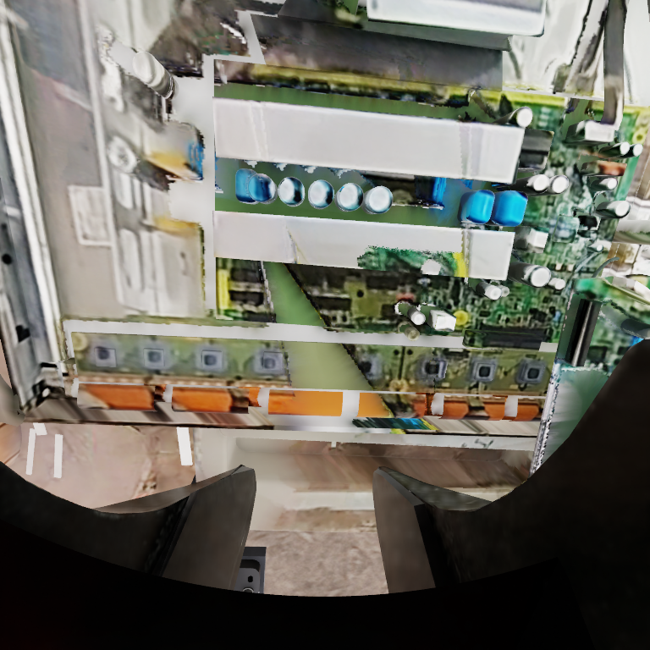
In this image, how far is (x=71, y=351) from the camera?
0.893 feet

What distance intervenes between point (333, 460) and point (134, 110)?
377mm

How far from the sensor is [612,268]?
0.890 feet

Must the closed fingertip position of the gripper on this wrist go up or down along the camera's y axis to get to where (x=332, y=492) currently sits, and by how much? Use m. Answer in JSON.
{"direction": "down", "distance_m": 0.133}

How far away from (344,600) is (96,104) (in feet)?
0.988

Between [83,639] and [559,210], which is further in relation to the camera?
[559,210]

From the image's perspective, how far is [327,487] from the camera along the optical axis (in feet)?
1.181

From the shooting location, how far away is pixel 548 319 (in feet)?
0.876

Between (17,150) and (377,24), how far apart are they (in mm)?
242

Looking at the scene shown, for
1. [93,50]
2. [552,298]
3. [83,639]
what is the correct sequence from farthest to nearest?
[552,298], [93,50], [83,639]

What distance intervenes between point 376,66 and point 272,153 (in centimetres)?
9.0

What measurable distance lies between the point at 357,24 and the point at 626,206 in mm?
213

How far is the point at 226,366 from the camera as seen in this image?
26.0 cm

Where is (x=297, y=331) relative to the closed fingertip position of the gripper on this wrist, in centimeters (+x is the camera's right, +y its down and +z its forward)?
(-1.8, -4.5, 15.8)

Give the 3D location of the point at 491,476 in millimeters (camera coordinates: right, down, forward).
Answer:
(198, 180, 392)

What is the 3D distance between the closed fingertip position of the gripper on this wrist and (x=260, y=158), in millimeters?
165

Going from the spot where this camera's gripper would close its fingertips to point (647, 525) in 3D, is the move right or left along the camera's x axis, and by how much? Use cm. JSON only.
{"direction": "right", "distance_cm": 2.5}

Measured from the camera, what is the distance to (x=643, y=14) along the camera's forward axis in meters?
0.219

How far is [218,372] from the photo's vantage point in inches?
10.29

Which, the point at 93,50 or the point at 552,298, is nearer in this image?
the point at 93,50

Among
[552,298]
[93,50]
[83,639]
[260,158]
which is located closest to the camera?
[83,639]

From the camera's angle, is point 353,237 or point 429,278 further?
point 429,278

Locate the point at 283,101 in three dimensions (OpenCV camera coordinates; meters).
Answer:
(-0.026, -0.143, 0.212)

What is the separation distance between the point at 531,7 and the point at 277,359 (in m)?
0.248

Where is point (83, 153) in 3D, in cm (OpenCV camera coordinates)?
(-16.7, -11.8, 22.8)

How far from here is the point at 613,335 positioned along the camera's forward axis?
8.04 inches

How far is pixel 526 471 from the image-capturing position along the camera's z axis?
37.6 cm
